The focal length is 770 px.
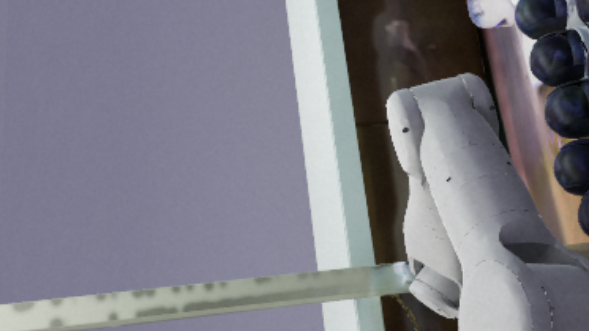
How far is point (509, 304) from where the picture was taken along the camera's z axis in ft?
2.055

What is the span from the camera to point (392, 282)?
3.924 feet

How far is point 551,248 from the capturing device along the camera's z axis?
2.340 feet

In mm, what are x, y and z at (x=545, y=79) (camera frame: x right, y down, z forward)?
(446, -154, 1337)

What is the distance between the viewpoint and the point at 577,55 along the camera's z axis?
4.299ft

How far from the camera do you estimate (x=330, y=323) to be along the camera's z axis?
1473 millimetres

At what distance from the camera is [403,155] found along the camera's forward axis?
2.819 ft

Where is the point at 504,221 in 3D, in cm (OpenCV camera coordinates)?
(19.6, 5.2, 70.2)

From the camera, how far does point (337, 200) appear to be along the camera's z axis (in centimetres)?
134.1

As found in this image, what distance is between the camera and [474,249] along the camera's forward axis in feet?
2.316

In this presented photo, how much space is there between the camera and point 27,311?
1.133 m
